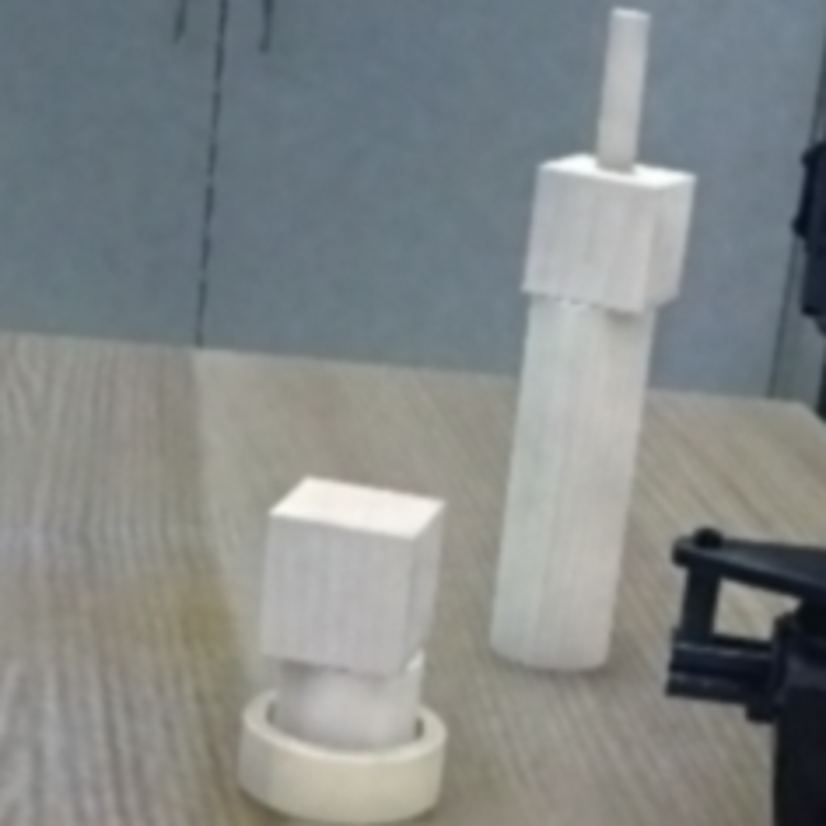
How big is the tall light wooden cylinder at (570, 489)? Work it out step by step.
Real size ≈ 8.9 cm
Edge pixels: (548, 668), (593, 305)
Size in the image = sqrt((593 - 548)^2 + (668 - 305)^2) = 366 px
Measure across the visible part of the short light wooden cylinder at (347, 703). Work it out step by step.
Real size ≈ 2.9 cm
Edge pixels: (276, 709), (419, 698)
Size in the image = sqrt((419 - 276)^2 + (709 - 698)^2) = 143 px
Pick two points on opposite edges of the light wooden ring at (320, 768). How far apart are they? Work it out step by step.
Real size ≈ 4.0 cm
Edge pixels: (241, 750), (440, 769)
Size in the image = sqrt((440 - 241)^2 + (769 - 750)^2) = 200 px
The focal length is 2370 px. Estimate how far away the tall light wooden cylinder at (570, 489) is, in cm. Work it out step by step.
Distance from the camera = focal length * real size / size in the image = 2370 * 8.9 / 366 = 57.6 cm
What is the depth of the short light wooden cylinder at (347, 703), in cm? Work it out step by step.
Distance from the camera = focal length * real size / size in the image = 2370 * 2.9 / 143 = 48.1 cm
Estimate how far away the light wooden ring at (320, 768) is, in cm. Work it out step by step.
Distance from the camera = focal length * real size / size in the image = 2370 * 4.0 / 200 = 47.4 cm
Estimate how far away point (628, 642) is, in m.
0.61
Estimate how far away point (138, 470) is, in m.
0.69
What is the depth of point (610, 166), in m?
0.55
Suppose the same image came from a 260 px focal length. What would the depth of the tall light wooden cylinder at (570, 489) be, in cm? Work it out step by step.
Distance from the camera = focal length * real size / size in the image = 260 * 8.9 / 366 = 6.3 cm
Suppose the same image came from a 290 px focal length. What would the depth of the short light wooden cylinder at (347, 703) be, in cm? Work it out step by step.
Distance from the camera = focal length * real size / size in the image = 290 * 2.9 / 143 = 5.9 cm
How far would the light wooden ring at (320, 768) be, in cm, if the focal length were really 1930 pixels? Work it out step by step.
Distance from the camera = focal length * real size / size in the image = 1930 * 4.0 / 200 = 38.6 cm
